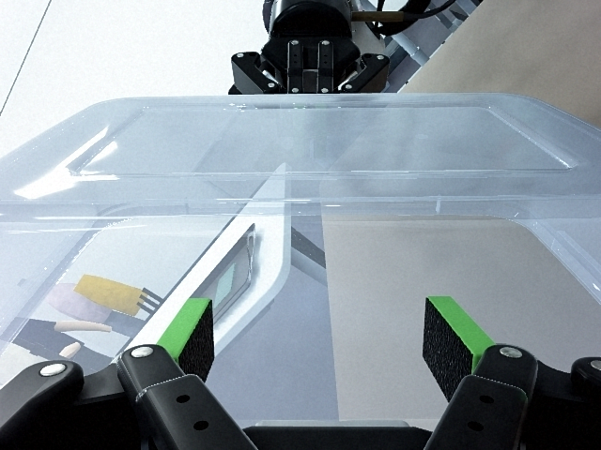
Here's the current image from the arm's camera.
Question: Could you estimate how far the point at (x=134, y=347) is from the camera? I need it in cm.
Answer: 10.7 cm

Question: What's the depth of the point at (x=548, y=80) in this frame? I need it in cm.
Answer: 44.0 cm

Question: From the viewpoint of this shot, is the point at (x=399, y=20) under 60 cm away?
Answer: Yes

